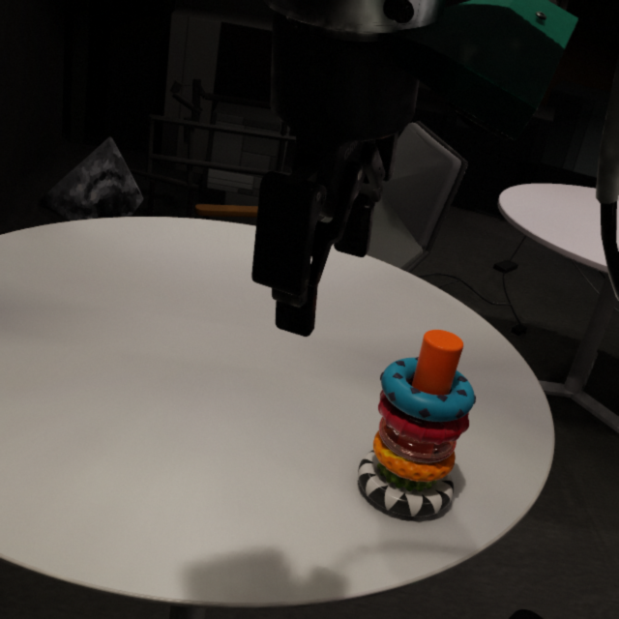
Question: Calculate the distance from the ring stacking stand located at (x=373, y=480) to the yellow-orange ring located at (x=386, y=459).
Answer: 3.4 centimeters

Question: Camera-to-blue ring located at (x=418, y=400) range?
Answer: About 78.4 centimeters from the camera.

Question: Depth to the ring stacking stand located at (x=373, y=480), please.
Answer: It's 85.1 centimeters away.

